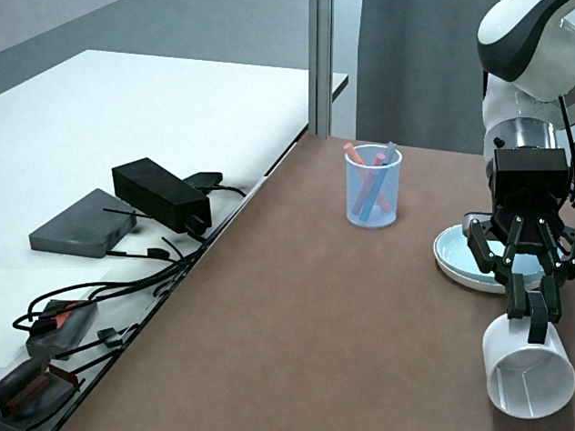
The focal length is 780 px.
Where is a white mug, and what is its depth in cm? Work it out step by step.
Location: (519, 369)
Edges: (503, 315), (545, 416)
Size in the image = √((545 - 503)² + (416 - 315)²) = 109 px
Physical size ≈ 11.5 cm
Depth = focal length · physical size / size in the image = 780 · 11.5 / 109 = 82.3 cm
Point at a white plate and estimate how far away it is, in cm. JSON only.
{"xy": [490, 287], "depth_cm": 109.2}
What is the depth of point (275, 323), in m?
1.04
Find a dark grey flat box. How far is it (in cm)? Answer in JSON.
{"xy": [55, 235], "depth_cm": 118.9}
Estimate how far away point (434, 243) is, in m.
1.19
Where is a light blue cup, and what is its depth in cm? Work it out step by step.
Location: (362, 210)
Edges: (373, 144), (373, 228)
Size in the image = 228 - 144 = 84 px
Physical size ≈ 14.1 cm
Depth = focal length · physical size / size in the image = 780 · 14.1 / 84 = 130.9 cm
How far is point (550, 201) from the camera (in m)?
0.89
